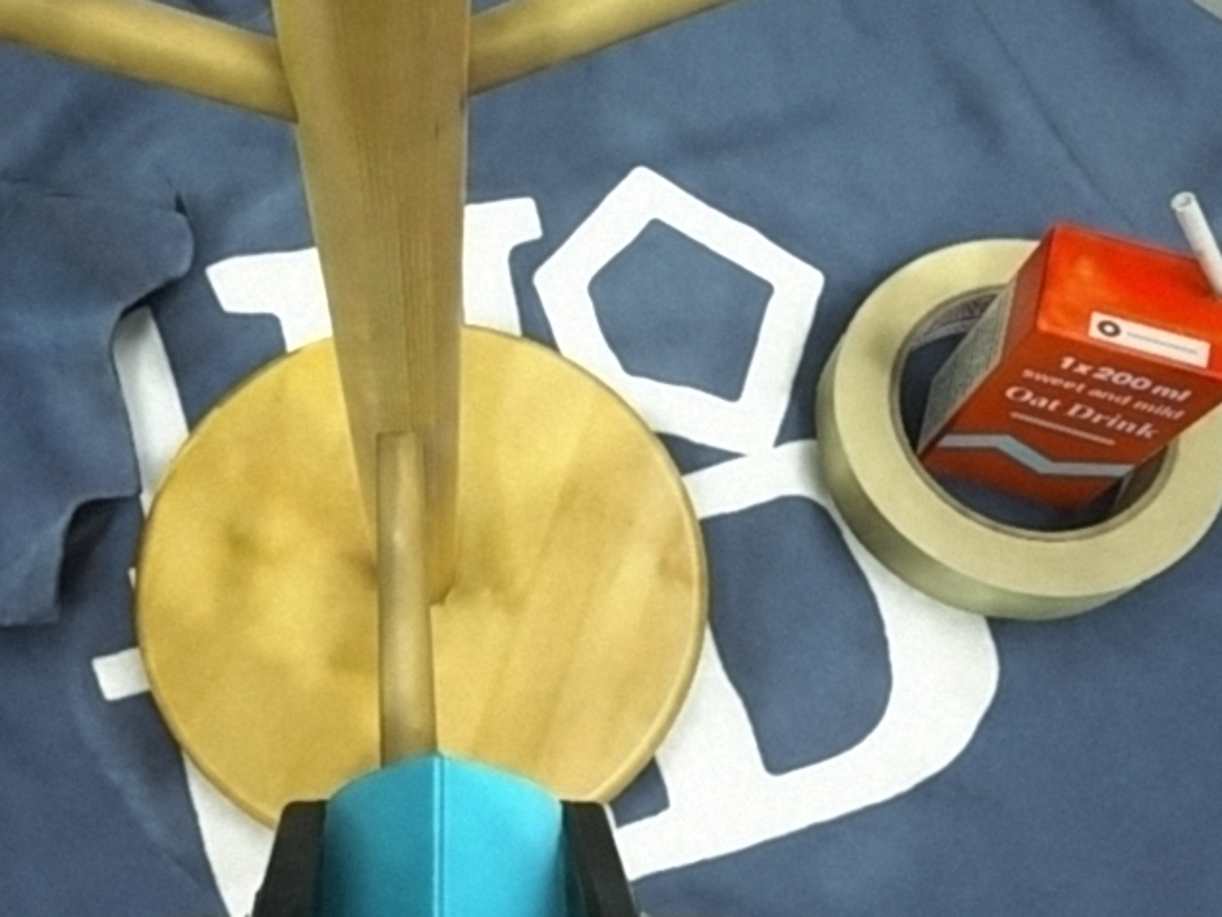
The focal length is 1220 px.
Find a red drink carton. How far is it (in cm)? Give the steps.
Position in the image: (1105, 394)
Opposite edges: (963, 339), (1217, 406)
Apparent span = sqrt((1217 - 963)^2 + (406 - 339)^2) = 263 px
True span: about 6.8 cm
Depth = focal length * true span / apparent span = 1220 * 6.8 / 263 = 31.5 cm
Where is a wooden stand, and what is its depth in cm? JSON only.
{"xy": [321, 612], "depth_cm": 34.4}
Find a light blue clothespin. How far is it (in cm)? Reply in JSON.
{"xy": [493, 865], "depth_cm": 14.2}
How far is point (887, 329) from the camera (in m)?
0.358
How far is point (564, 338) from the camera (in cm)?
38.4
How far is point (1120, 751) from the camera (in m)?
0.341
